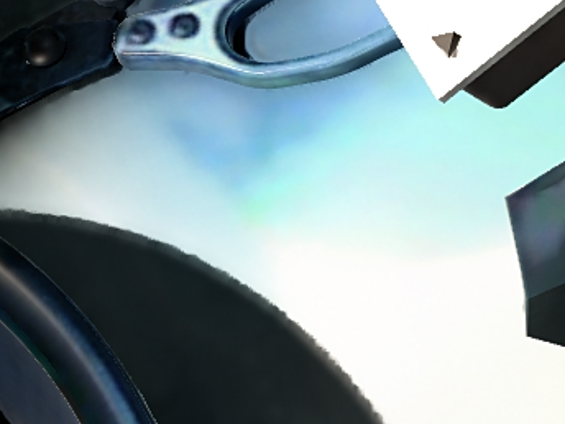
Prompt: Estimate, in the real 3D scene, the distance from the spot at 523,168 to the spot at 280,365.
Response: 0.077 metres

Prompt: Where along the depth axis is the spot at 69,303, counting from the camera?
Response: 0.458 metres

Prompt: Depth of the spot at 280,365 from the viewer?
Response: 0.539 metres

